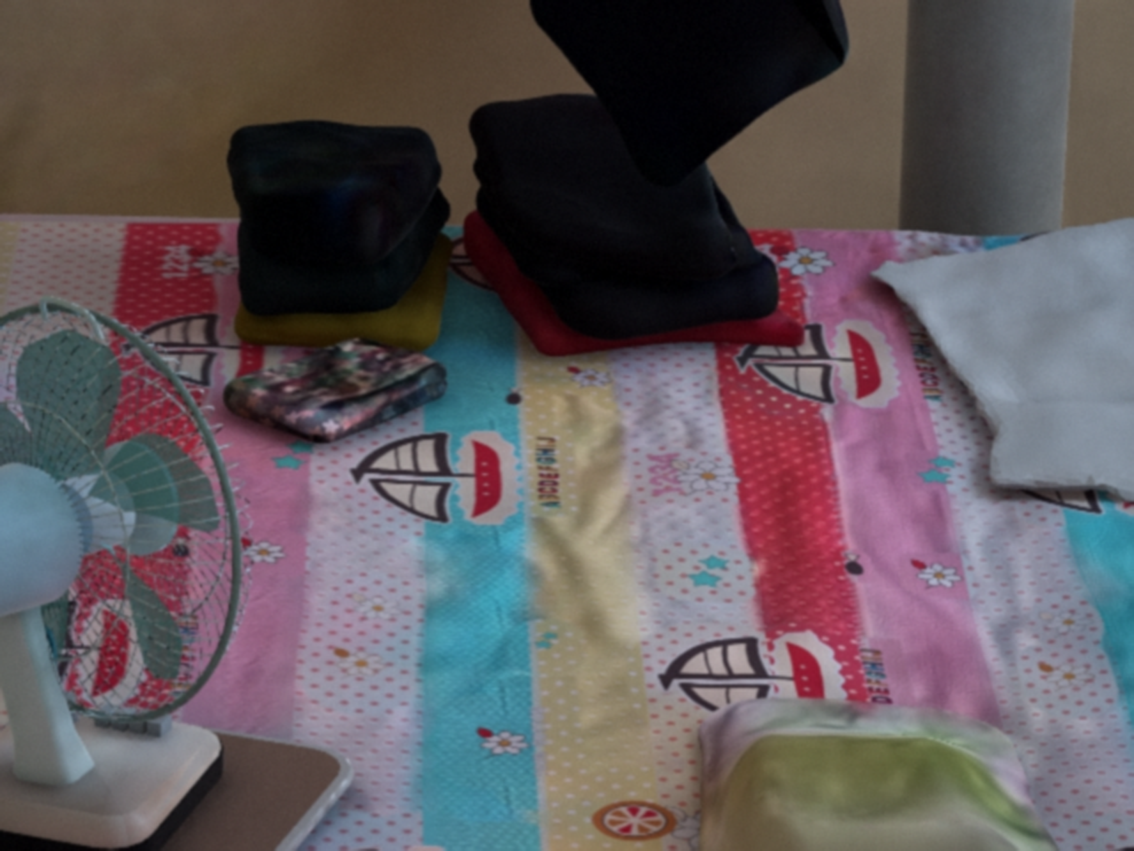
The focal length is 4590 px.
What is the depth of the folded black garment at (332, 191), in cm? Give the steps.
Actual span ≈ 20.0 cm
Endpoints: (232, 185), (432, 198)
Apparent span = √((432 − 232)² + (198 − 185)²) = 200 px
Distance from the camera = focal length × actual span / apparent span = 4590 × 20.0 / 200 = 459.0 cm
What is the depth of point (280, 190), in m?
4.412
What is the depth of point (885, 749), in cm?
358.8
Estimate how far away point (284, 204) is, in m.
4.393
